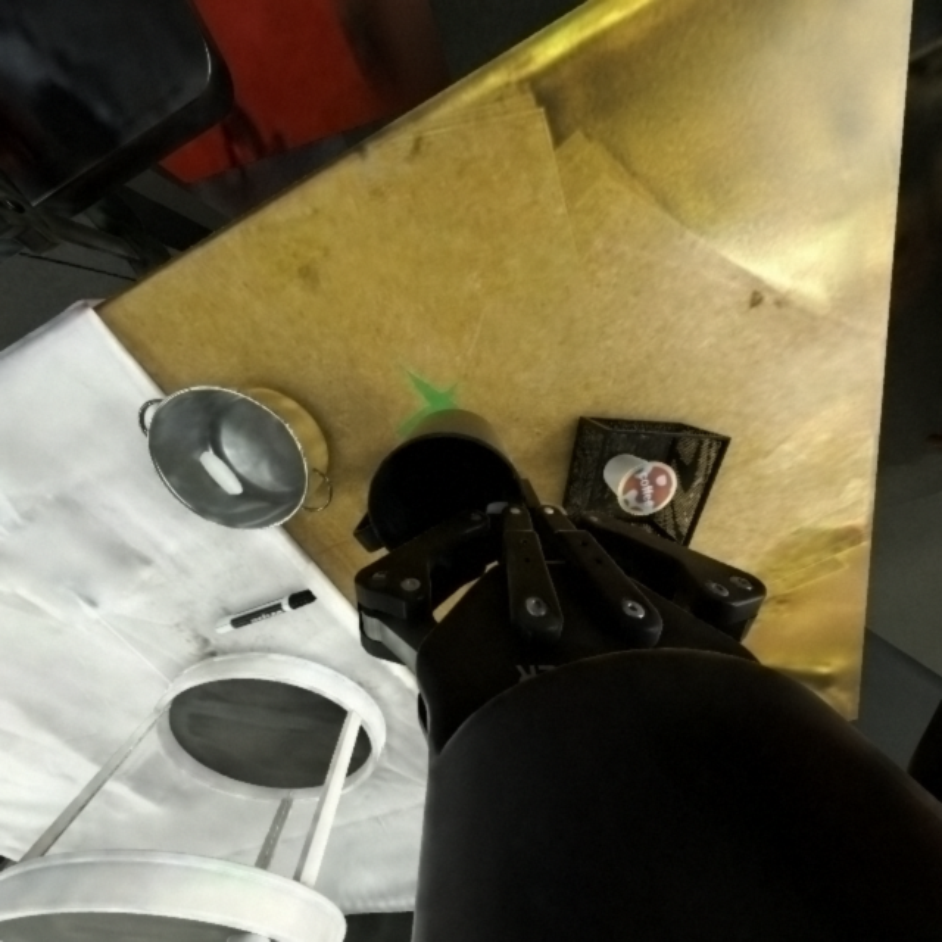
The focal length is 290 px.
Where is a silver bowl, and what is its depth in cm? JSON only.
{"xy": [280, 448], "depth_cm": 27.7}
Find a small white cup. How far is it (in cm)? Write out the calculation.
Position in the image: (651, 484)
Opposite edges: (631, 513), (644, 461)
Span in the image = sqrt((644 - 631)^2 + (513 - 461)^2) = 54 px
Physical span ≈ 4.9 cm
Distance from the camera = focal length * physical span / span in the image = 290 * 4.9 / 54 = 26.3 cm
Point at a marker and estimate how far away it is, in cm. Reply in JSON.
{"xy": [221, 624], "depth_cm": 33.6}
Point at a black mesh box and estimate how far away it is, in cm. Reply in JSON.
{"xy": [688, 477], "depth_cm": 26.4}
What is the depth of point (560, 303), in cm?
23.9
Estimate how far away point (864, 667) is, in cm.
52.7
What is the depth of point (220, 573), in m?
0.328
